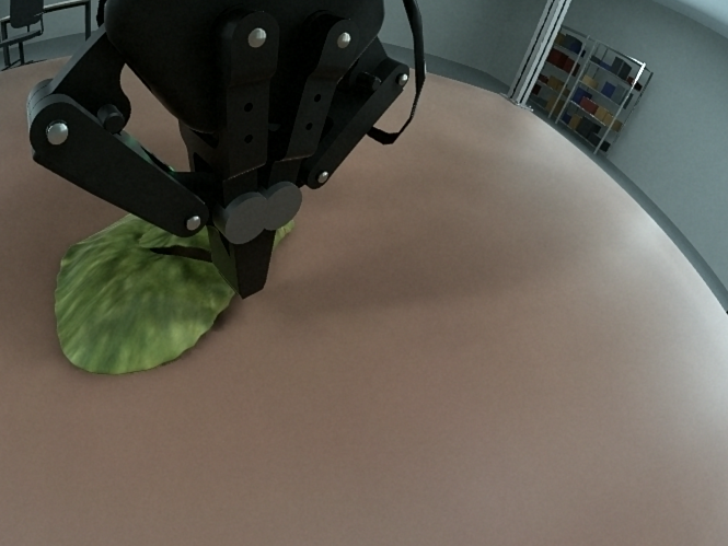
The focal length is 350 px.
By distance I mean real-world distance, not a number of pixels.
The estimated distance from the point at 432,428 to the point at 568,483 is 8.6 cm.
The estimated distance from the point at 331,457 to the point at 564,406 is 14.1 cm.
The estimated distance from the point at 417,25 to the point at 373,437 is 15.4 cm.
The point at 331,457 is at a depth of 12.8 cm.
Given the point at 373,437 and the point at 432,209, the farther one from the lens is the point at 432,209.
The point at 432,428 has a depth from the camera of 14.9 cm.
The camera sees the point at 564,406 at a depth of 17.6 cm.
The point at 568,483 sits 14.1 cm from the camera.
